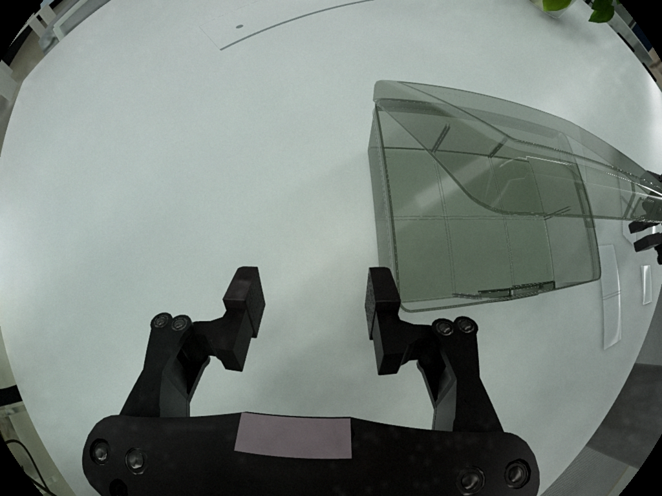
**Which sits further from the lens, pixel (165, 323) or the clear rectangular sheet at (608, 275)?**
The clear rectangular sheet at (608, 275)

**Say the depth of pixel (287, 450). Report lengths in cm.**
3.5 cm

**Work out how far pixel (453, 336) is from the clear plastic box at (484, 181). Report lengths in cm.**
4.0 cm

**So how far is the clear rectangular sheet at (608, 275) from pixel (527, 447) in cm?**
28.0 cm

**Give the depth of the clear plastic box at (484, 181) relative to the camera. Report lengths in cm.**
4.2 cm

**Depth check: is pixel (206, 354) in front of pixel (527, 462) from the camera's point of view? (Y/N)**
N

